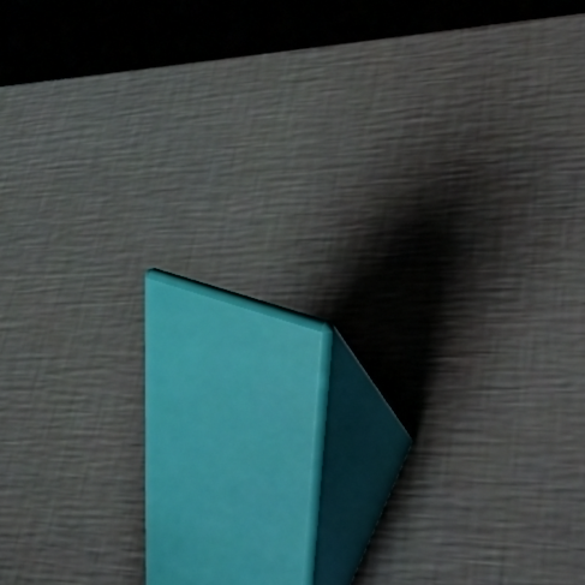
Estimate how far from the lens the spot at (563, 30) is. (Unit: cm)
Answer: 18.2 centimeters
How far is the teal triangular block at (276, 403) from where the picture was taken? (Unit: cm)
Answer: 13.0 centimeters
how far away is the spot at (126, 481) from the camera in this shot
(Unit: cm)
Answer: 17.1 centimeters
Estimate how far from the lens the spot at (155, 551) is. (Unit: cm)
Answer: 15.1 centimeters
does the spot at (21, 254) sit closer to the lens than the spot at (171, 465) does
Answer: no
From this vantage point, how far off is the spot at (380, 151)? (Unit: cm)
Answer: 18.4 centimeters
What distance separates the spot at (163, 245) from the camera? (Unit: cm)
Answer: 19.1 centimeters
